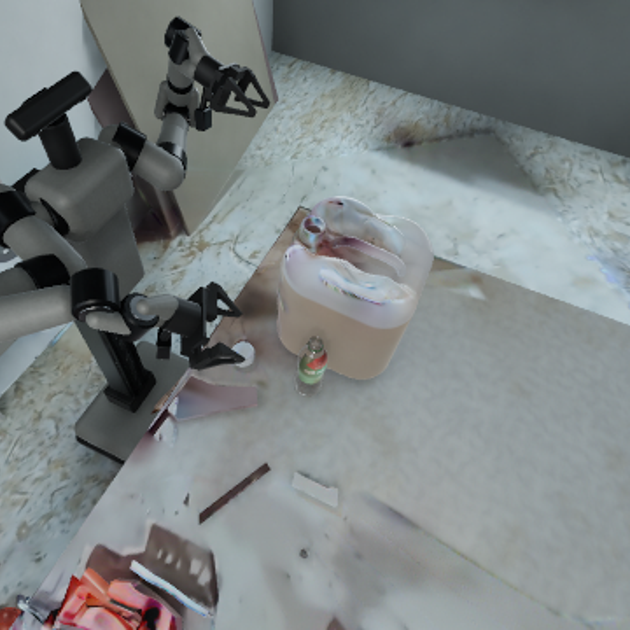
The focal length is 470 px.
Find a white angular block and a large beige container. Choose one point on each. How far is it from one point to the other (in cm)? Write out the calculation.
White angular block: pixel (324, 490), depth: about 91.5 cm
Large beige container: pixel (354, 291), depth: about 86.4 cm
Gap across the image: about 39.0 cm
Depth gap = 91.5 - 86.4 = 5.1 cm
Straight-line distance = sqrt(gap across the image^2 + depth gap^2) = sqrt(39.0^2 + 5.1^2) = 39.3 cm
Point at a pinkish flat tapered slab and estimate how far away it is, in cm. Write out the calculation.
Location: (212, 396)
Edges: (173, 401), (248, 386)
Span in pixels = sqrt((248 - 173)^2 + (401 - 386)^2) = 76 px
Actual span: about 16.5 cm
Depth = focal length * actual span / span in pixels = 470 * 16.5 / 76 = 102.0 cm
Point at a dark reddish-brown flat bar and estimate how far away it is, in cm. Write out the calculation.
Location: (238, 490)
Edges: (199, 519), (268, 465)
Span in pixels = sqrt((268 - 199)^2 + (519 - 465)^2) = 88 px
Actual span: about 16.4 cm
Depth = focal length * actual span / span in pixels = 470 * 16.4 / 88 = 87.6 cm
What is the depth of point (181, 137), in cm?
117.2
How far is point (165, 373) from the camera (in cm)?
194.2
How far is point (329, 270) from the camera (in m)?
0.87
